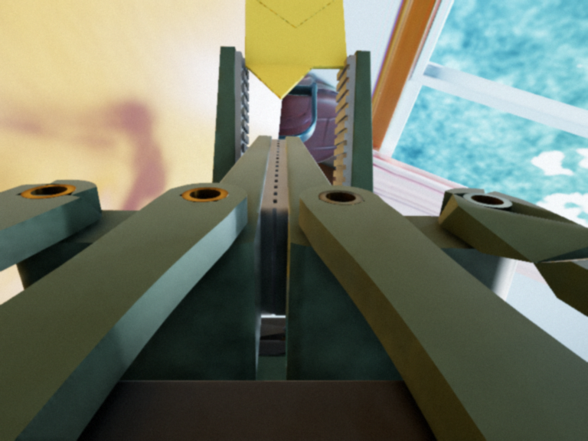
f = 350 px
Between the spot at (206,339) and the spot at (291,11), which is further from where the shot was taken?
spot at (291,11)

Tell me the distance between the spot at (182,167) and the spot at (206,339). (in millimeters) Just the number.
297

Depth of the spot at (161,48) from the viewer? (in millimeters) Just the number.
238

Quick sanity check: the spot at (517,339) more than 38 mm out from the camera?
No

